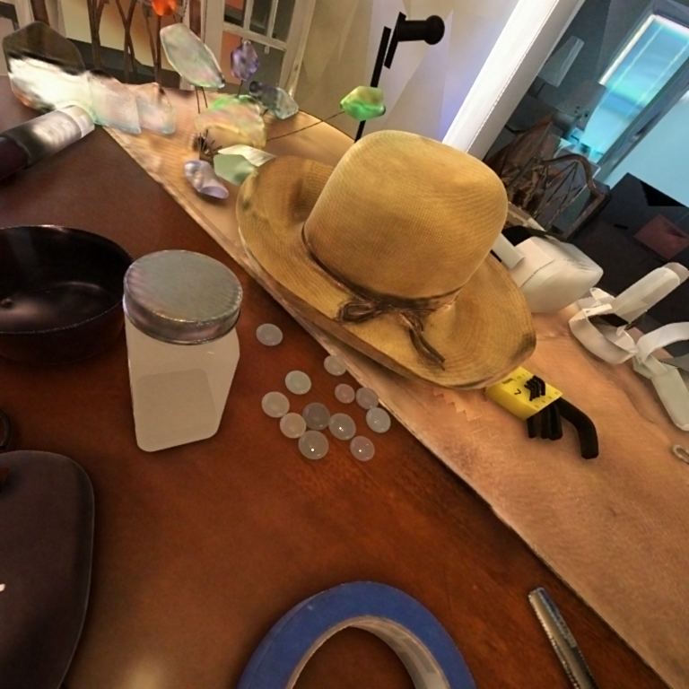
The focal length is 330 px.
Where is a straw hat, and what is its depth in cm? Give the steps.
Position in the image: (378, 229)
Edges: (357, 141), (407, 377)
Size in pixels = √((407 − 357)² + (377 − 141)²) = 241 px
Actual size ≈ 20.2 cm
Depth = focal length × actual size ÷ size in pixels = 330 × 20.2 ÷ 241 = 27.7 cm
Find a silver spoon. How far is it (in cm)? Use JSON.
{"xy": [568, 648], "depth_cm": 19.5}
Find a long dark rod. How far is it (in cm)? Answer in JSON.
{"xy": [34, 148], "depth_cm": 28.2}
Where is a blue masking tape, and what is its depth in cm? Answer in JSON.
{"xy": [405, 614], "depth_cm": 15.6}
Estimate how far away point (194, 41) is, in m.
0.343
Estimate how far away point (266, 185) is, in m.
0.381
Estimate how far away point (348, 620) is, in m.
0.146
